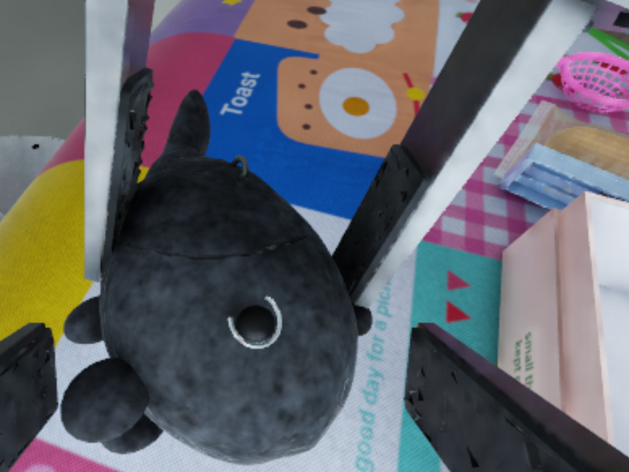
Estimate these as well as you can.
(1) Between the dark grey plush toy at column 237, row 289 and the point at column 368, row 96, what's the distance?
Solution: 32.1 cm
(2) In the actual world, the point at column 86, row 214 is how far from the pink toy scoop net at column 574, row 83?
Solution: 40.5 cm
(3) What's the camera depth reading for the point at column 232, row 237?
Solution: 8.6 cm
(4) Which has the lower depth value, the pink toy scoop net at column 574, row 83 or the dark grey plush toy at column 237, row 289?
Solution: The dark grey plush toy
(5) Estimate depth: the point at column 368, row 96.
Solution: 36.4 cm
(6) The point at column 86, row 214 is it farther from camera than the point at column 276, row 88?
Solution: No
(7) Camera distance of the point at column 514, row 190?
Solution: 32.2 cm
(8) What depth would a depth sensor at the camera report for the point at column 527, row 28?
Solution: 7.8 cm
